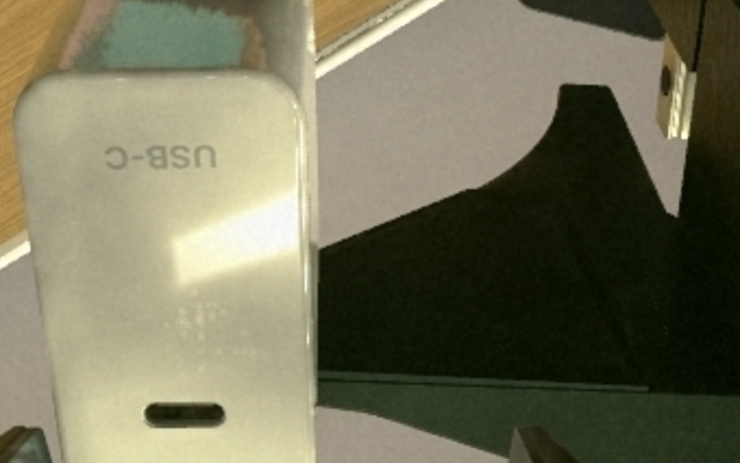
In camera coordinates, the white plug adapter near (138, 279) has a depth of 0.136 m.
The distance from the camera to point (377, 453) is 0.683 m.
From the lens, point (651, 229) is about 0.216 m away.
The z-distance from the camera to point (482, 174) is 0.708 m.
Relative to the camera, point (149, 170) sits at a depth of 0.130 m.
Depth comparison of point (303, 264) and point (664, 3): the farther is point (664, 3).
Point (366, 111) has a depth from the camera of 0.724 m.
